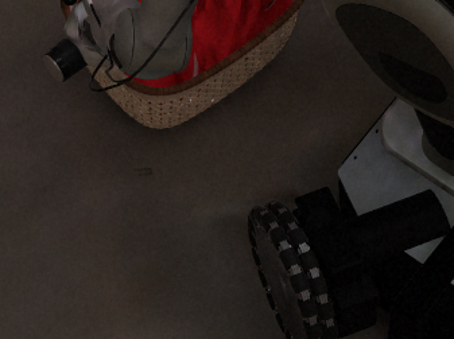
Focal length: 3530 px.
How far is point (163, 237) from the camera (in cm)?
448.8
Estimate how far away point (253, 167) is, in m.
4.521
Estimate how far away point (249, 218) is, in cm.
434.0
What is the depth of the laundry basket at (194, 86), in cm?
453.6
